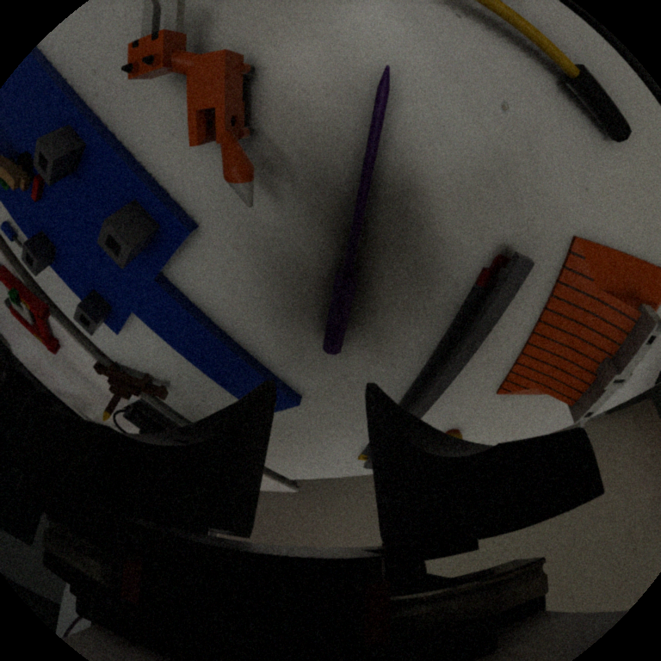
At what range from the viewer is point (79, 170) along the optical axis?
0.408 feet

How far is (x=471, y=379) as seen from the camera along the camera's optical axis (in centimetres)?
23.2

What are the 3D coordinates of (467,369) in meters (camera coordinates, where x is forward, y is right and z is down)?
(0.224, 0.119, 0.034)

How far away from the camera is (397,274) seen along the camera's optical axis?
6.86 inches

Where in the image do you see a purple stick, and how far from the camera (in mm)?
(336, 342), 200 mm

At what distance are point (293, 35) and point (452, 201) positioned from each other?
0.408 feet

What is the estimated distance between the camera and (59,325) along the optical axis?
10.97 inches

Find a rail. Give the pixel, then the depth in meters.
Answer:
(469, 337), 0.169 meters

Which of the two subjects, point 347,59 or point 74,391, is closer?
point 347,59

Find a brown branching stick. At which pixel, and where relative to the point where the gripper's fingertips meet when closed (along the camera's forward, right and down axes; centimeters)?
(125,391), offset (15.1, -25.9, 5.4)

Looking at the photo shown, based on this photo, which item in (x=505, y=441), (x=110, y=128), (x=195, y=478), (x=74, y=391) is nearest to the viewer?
(x=195, y=478)

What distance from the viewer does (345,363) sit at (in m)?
0.239

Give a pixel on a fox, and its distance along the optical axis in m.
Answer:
(217, 99), 0.086 m

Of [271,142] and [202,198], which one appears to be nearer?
[271,142]

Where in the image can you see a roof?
[591, 320]

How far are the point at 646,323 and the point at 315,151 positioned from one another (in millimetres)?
244

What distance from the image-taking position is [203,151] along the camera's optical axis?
0.432 feet

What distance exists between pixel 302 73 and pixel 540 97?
0.124 m

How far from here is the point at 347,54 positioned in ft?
0.294

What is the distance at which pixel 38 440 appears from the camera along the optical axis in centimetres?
2.6

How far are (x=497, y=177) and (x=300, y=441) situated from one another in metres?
0.364

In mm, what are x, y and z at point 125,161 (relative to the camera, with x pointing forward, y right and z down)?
(124, -132, -109)
